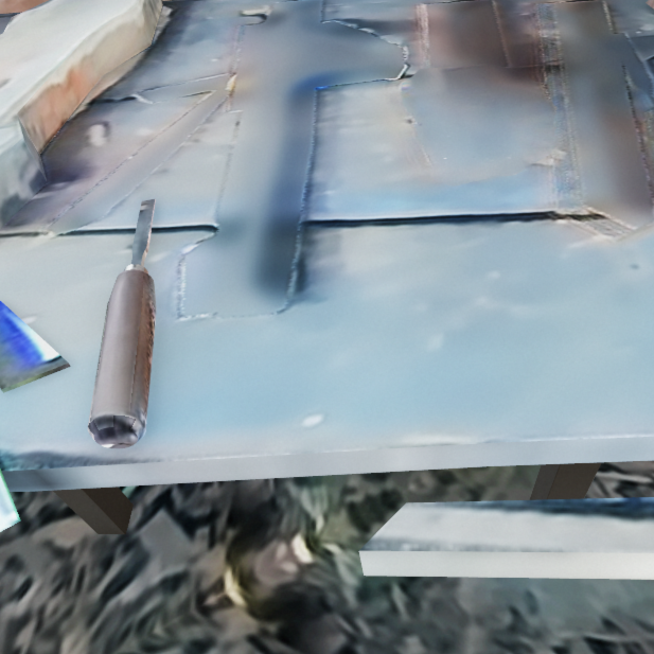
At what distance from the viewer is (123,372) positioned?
38.3cm

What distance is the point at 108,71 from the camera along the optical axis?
71.0 centimetres

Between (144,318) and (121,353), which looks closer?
(121,353)

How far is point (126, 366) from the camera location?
38.7 cm

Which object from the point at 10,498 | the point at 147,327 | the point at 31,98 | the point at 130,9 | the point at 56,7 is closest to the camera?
the point at 10,498

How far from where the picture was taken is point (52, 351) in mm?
440

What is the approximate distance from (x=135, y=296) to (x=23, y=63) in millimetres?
395

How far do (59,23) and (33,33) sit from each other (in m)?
0.032

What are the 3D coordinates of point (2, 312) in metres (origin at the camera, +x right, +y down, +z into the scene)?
(-0.249, -0.011, 0.471)

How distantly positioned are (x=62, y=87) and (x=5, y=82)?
5.5cm

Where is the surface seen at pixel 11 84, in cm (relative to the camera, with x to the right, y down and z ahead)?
(-32.2, -24.6, 62.6)

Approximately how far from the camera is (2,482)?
14.79 inches

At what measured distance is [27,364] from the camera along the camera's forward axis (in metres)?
0.435

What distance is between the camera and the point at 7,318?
466 mm

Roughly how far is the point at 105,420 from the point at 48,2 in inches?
25.54

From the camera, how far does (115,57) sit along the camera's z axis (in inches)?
27.93

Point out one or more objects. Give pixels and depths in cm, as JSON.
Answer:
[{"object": "blue scrap", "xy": [19, 366], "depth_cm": 43.4}, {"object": "chisel", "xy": [131, 314], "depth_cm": 41.5}]
